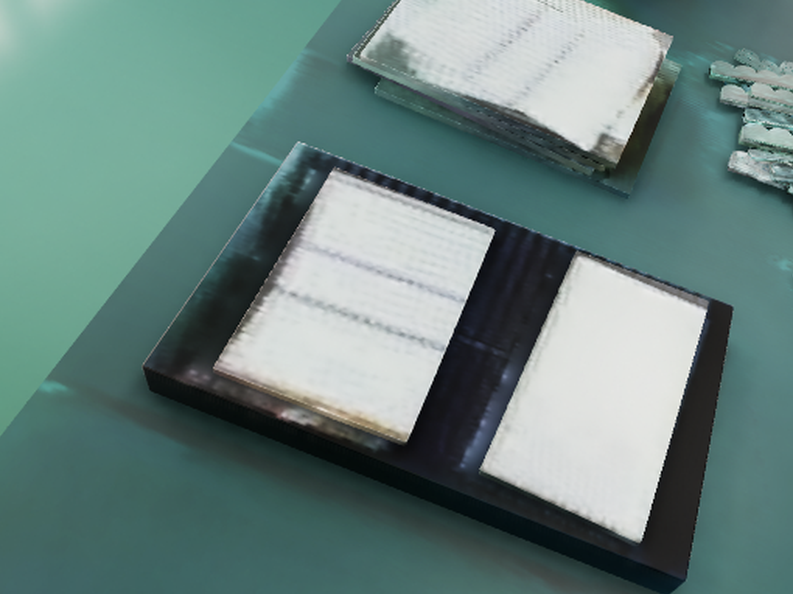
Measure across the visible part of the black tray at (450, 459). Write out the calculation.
Real span ≈ 42.7 cm
Edge pixels: (216, 258), (707, 454)
Apparent span = √((707 - 216)² + (454 - 258)²) = 529 px
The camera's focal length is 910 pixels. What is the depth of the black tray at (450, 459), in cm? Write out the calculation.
Depth = focal length · real span / apparent span = 910 · 42.7 / 529 = 73.5 cm
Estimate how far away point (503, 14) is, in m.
0.98
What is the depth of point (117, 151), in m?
1.80
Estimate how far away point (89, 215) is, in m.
1.71
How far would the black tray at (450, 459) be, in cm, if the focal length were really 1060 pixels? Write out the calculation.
Depth = focal length · real span / apparent span = 1060 · 42.7 / 529 = 85.6 cm
